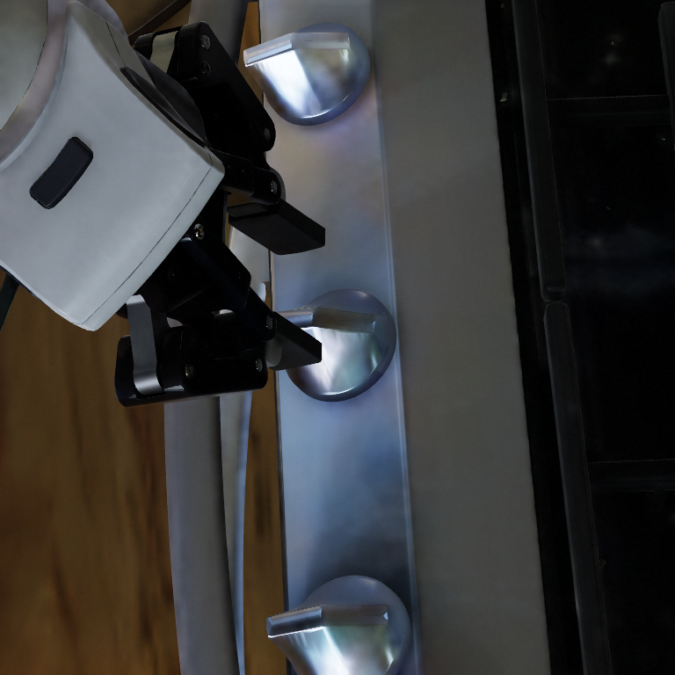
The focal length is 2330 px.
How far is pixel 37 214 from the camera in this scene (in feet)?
2.191

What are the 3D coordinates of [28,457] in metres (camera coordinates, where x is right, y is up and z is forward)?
(-0.253, -0.098, 1.906)

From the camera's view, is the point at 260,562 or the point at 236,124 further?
the point at 260,562

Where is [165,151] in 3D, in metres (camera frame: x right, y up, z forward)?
(-0.049, 0.053, 0.660)

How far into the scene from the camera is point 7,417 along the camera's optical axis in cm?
192.3

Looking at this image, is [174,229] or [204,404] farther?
[204,404]

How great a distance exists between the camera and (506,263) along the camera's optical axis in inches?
36.16

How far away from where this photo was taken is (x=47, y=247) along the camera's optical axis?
0.666 metres

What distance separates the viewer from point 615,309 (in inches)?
37.49

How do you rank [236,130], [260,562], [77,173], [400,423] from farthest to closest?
[260,562] > [400,423] > [236,130] > [77,173]

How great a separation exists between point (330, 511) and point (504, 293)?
10.9 centimetres

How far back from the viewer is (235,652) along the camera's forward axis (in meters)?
0.941

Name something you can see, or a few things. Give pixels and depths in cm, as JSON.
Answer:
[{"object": "stove knob", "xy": [336, 631], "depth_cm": 83.9}, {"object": "gas stove", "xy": [563, 385], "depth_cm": 88.6}, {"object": "oven door handle", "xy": [185, 455], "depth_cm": 98.0}]

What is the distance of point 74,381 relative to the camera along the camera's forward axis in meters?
1.938

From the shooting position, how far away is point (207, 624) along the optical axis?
94.4cm

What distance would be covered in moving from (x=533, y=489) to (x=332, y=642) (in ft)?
0.341

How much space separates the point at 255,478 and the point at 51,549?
174mm
